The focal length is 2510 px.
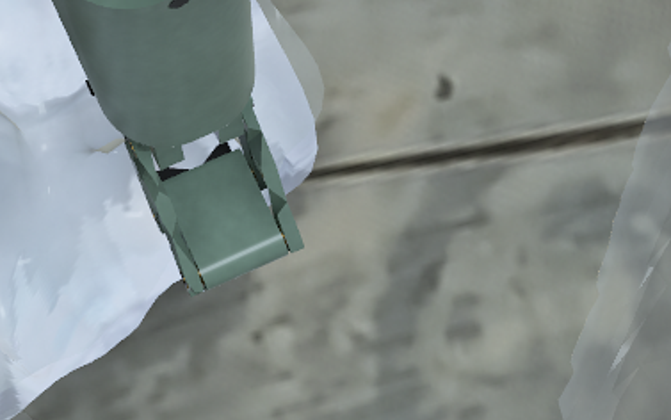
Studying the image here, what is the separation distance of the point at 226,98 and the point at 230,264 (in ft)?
0.226

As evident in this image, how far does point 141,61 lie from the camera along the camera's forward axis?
0.563 m

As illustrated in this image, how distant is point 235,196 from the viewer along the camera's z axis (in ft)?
2.184

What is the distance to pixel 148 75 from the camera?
1.876ft

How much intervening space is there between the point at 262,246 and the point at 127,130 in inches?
2.51

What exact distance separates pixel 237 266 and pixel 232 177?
0.080 ft

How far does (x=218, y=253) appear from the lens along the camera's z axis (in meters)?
0.661

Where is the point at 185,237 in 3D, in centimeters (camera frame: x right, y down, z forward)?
(-3.9, 0.7, 66.2)

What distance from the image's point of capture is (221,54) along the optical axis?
0.578 meters

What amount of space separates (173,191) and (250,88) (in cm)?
5.9

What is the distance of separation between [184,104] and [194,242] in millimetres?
75

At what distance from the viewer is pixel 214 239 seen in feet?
2.172

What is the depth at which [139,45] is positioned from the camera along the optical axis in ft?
1.817

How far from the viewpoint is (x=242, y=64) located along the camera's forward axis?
598 millimetres

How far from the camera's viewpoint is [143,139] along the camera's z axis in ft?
2.021

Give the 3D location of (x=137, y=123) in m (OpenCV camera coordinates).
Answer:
(-0.048, -0.021, 0.605)

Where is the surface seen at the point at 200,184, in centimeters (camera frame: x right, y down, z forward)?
(-3.6, -0.7, 66.7)

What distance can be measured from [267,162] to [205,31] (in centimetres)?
9.4
